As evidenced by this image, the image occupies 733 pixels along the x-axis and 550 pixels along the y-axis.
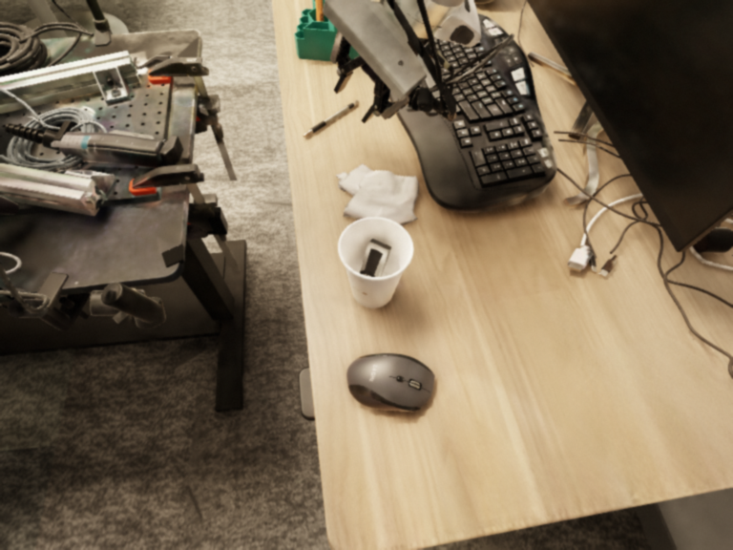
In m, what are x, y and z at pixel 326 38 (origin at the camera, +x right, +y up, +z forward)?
(-0.076, 0.452, 0.796)

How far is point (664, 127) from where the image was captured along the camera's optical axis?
51.3cm

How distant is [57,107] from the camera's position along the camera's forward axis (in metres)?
0.73

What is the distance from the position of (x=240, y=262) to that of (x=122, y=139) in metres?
0.81

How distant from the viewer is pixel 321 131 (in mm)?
737

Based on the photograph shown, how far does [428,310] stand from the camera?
1.868ft

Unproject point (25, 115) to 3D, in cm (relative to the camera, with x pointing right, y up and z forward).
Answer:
(-58.6, 27.5, 71.5)

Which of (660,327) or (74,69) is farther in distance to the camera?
(74,69)

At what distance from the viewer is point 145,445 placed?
3.814 feet

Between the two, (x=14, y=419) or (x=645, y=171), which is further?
(x=14, y=419)

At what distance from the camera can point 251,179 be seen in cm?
165.1

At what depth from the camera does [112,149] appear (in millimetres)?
629

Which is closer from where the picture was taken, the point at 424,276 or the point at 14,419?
the point at 424,276

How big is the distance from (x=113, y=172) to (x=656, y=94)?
775 mm

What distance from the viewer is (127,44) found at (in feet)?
2.76

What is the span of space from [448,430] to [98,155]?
64.0cm

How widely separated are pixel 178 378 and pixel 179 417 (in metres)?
0.12
